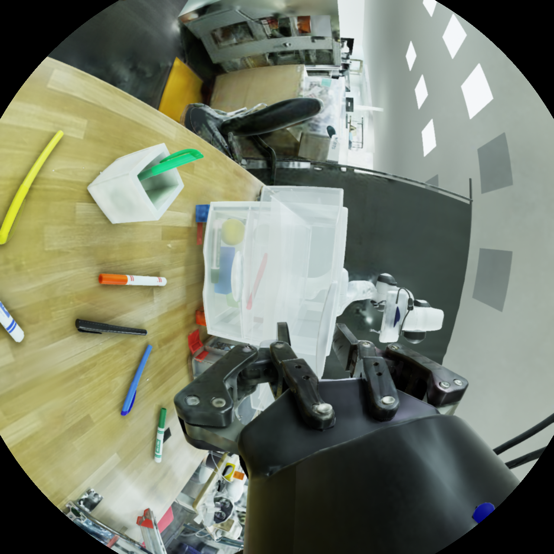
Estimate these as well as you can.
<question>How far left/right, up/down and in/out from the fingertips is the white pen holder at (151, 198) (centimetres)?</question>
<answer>Head 18.6cm left, 13.0cm up and 10.3cm forward.</answer>
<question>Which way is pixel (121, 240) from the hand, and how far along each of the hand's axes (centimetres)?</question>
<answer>That's 24.7cm left, 7.9cm up and 11.2cm forward.</answer>
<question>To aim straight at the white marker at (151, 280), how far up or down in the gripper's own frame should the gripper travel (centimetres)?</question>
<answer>Should be 1.1cm up.</answer>
